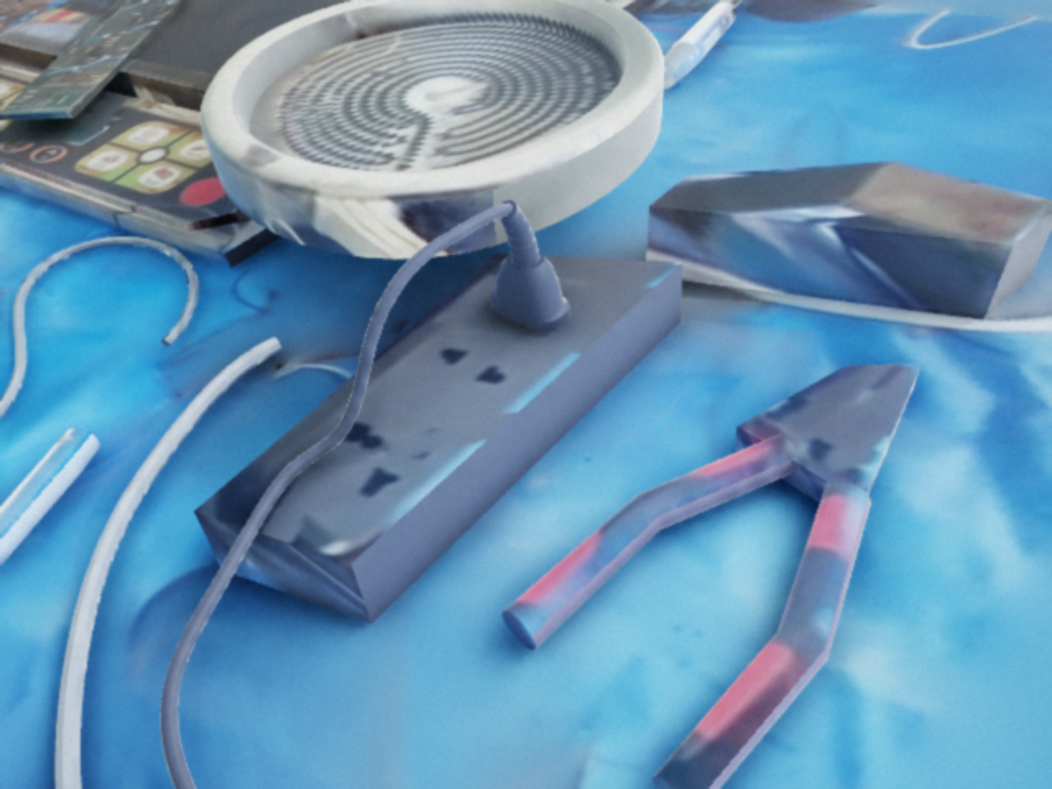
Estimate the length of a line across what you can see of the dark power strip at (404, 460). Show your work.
Physical size ≈ 15.7 cm
Edges: (273, 588), (610, 259)
Size in pixels = sqrt((610 - 273)^2 + (588 - 259)^2) = 471 px
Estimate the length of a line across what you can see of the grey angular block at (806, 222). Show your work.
Physical size ≈ 13.8 cm
Edges: (652, 202), (1040, 253)
Size in pixels = sqrt((1040 - 652)^2 + (253 - 202)^2) = 391 px
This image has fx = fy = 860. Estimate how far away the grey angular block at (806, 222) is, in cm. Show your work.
Depth = focal length * physical size / size in pixels = 860 * 13.8 / 391 = 30.4 cm
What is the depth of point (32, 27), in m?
0.530
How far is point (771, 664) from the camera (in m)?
0.208
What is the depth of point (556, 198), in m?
0.309
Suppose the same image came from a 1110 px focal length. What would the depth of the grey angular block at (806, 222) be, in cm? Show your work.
Depth = focal length * physical size / size in pixels = 1110 * 13.8 / 391 = 39.2 cm
